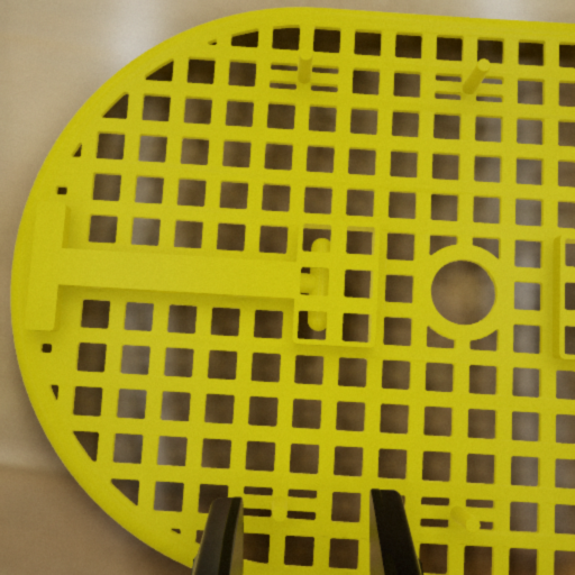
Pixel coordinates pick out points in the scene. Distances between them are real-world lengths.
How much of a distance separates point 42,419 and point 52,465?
0.063 feet

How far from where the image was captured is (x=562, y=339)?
0.167 metres

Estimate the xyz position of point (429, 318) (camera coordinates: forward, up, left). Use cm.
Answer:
(17.2, -0.8, -3.6)

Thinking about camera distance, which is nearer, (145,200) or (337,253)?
(337,253)

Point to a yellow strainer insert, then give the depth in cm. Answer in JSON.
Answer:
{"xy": [216, 277], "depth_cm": 16.8}

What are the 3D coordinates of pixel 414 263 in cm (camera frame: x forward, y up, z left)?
(17.4, 0.6, -3.2)

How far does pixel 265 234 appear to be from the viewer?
7.45 inches

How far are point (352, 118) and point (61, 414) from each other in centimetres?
11.1

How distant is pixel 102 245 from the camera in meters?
0.173

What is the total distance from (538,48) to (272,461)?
13.8 cm

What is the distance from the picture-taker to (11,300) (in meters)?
0.173

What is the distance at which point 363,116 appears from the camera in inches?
7.63

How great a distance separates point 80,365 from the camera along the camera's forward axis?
184 millimetres

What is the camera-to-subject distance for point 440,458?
182 mm

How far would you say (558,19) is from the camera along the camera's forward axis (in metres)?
0.198

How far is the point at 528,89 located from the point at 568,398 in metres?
0.087

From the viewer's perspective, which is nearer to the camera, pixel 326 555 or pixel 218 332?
pixel 326 555
